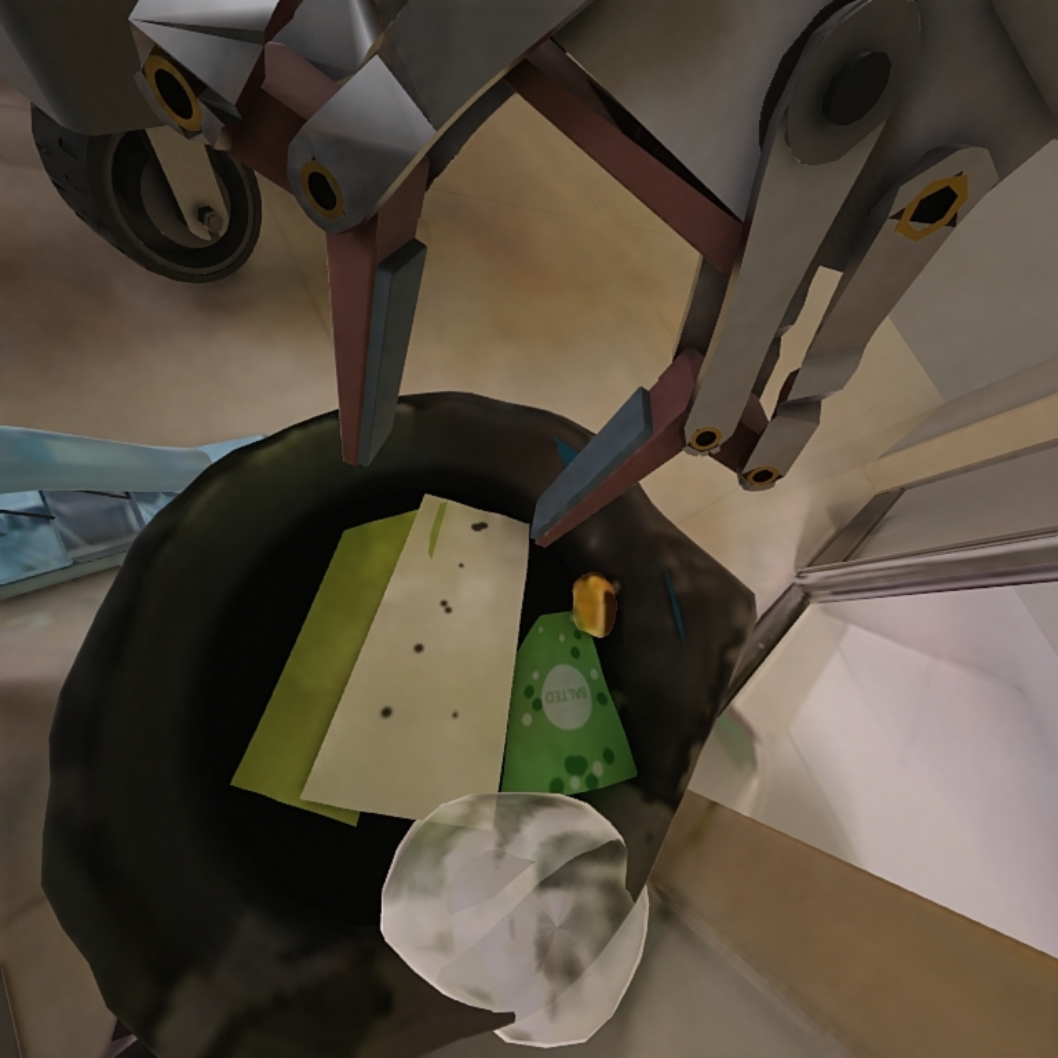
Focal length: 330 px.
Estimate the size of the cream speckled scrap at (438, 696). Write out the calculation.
True span ~ 18.2 cm
Edges: (390, 815), (512, 518)
Span in pixels = sqrt((512 - 390)**2 + (815 - 518)**2) = 321 px
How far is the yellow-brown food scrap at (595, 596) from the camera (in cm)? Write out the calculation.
True span ~ 4.7 cm
Edges: (595, 572), (595, 636)
Span in pixels = 636 - 572 = 64 px
Distance = focal length * true span / span in pixels = 330 * 4.7 / 64 = 24.2 cm
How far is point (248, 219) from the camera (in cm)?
38.9
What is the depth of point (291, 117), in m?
0.046
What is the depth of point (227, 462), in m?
0.135
